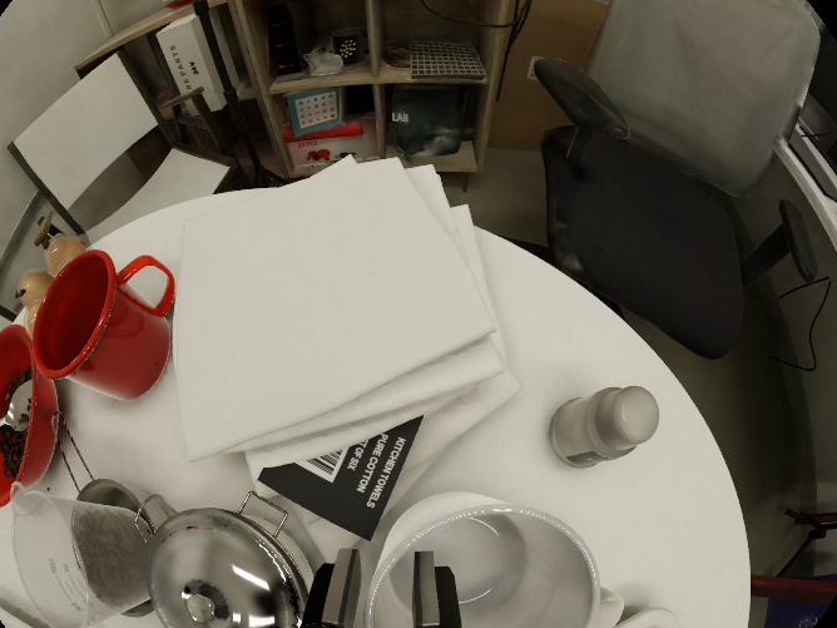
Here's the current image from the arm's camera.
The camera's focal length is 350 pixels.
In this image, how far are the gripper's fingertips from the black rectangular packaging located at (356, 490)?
Around 43 mm
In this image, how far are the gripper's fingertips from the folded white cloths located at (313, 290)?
Around 122 mm
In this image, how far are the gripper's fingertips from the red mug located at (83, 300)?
Around 275 mm
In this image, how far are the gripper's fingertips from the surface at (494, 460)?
Around 101 mm
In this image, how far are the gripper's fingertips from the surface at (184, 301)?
Around 166 mm
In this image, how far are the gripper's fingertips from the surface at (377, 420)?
Around 65 mm
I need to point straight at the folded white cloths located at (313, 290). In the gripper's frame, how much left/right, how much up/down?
35 mm left / 100 mm up
